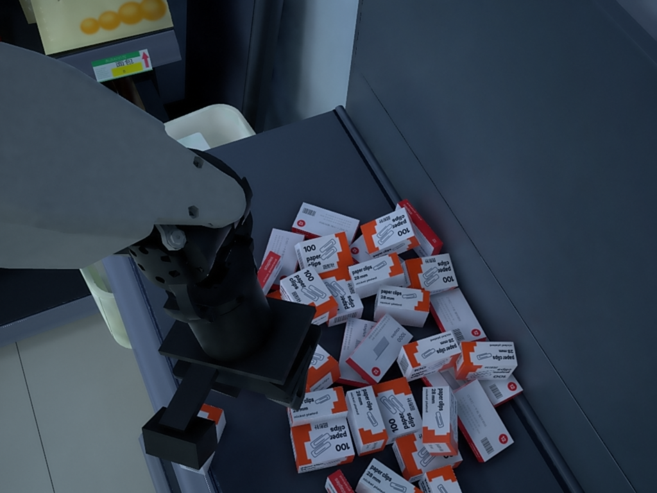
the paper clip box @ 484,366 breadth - 0.06 m
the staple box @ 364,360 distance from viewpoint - 0.68 m
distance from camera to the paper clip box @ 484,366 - 0.66 m
